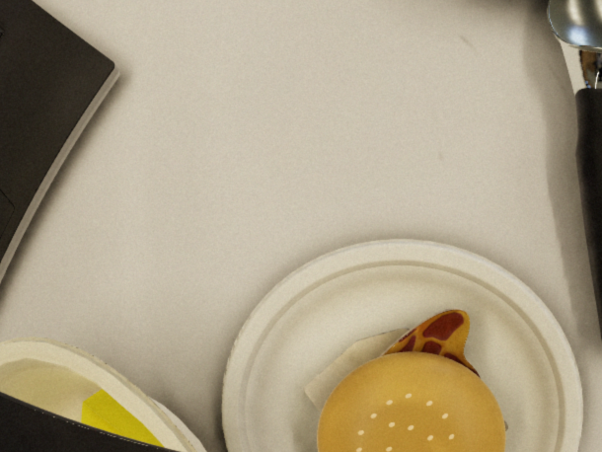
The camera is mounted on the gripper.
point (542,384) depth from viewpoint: 17.4 centimetres
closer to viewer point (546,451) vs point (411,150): point (546,451)
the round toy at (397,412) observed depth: 15.9 centimetres
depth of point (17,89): 25.1 centimetres
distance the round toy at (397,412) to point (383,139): 11.7 centimetres
